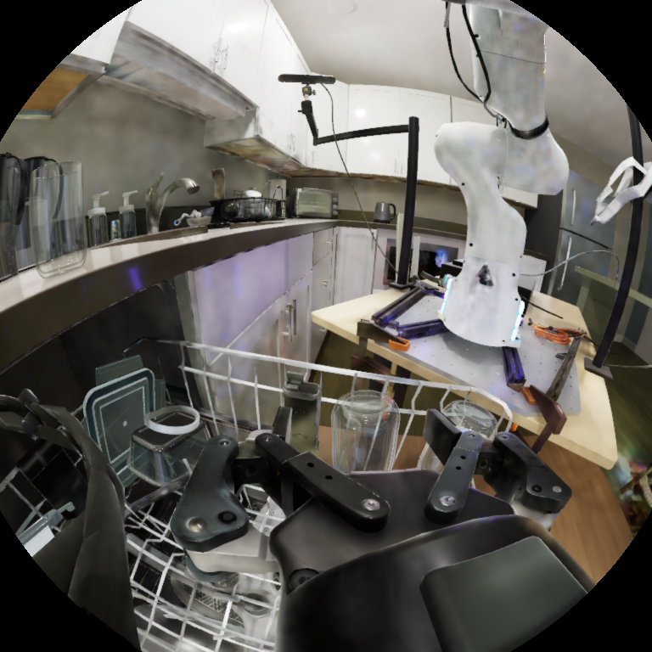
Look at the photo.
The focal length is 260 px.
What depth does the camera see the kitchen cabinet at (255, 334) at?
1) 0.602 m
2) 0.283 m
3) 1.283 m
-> 1
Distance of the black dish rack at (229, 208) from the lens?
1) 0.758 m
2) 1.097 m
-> 2
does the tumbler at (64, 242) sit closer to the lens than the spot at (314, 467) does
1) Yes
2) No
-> 2
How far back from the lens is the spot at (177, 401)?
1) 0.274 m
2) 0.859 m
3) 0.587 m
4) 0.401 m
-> 4
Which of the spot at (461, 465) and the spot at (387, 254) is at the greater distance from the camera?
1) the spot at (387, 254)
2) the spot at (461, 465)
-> 1
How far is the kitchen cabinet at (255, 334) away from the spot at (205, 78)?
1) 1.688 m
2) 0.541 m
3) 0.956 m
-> 3
